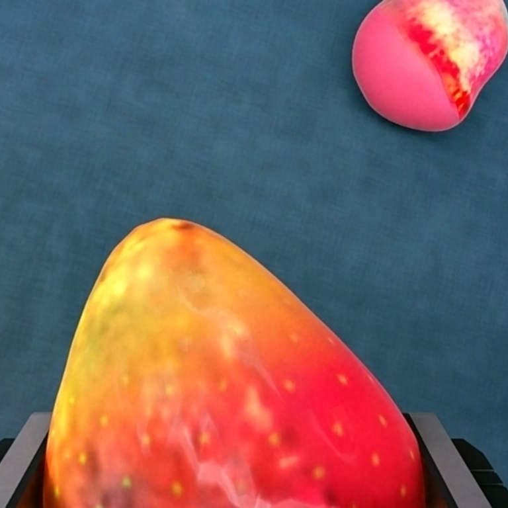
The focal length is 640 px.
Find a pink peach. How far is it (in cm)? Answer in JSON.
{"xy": [424, 60], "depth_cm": 31.0}
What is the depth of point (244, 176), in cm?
35.8
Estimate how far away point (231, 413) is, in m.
0.09
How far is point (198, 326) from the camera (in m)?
0.10
